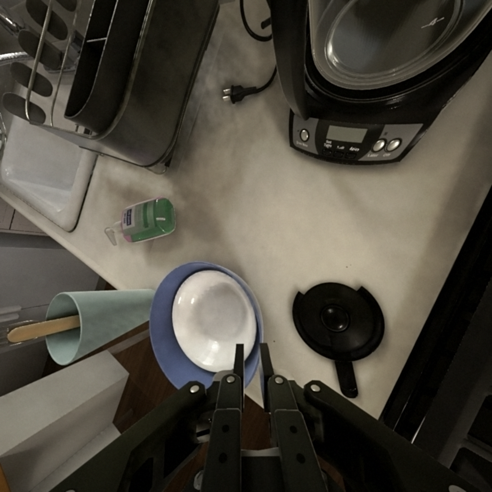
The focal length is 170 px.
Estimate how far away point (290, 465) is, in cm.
5.2
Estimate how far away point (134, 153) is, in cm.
24.7
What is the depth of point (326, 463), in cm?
96.1
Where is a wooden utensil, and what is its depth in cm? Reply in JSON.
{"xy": [34, 333], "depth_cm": 21.5}
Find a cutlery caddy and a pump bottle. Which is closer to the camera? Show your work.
Cutlery caddy: pixel (91, 94), depth ≈ 17.5 cm
Pump bottle: pixel (143, 218), depth ≈ 29.2 cm
Depths: 17.5 < 29.2
Closer to the camera: cutlery caddy
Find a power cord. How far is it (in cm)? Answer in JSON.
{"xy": [240, 92], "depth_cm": 26.9}
